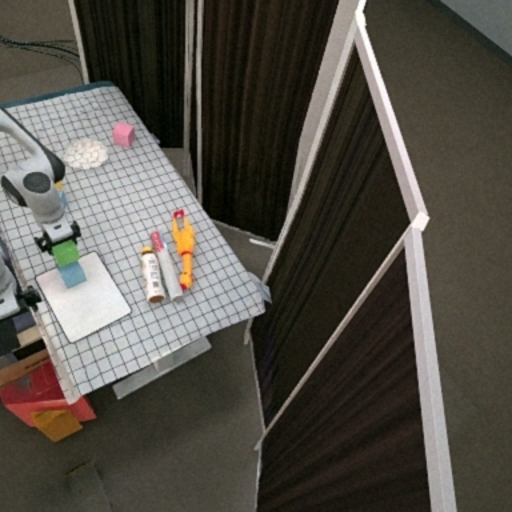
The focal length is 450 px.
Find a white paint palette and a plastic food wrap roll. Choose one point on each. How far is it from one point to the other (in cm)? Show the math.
White paint palette: at (79, 159), depth ~ 191.7 cm
Plastic food wrap roll: at (176, 294), depth ~ 161.2 cm
Offset across the image ~ 72.1 cm
Depth offset = 191.7 - 161.2 = 30.5 cm
Distance = sqrt(offset across the image**2 + depth offset**2) = sqrt(72.1**2 + 30.5**2) = 78.3 cm
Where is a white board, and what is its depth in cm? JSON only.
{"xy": [99, 295], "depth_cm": 160.8}
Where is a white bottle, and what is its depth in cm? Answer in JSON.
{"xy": [158, 292], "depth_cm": 158.4}
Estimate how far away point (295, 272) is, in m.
1.452
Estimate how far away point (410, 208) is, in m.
0.707
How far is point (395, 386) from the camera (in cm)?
65.1
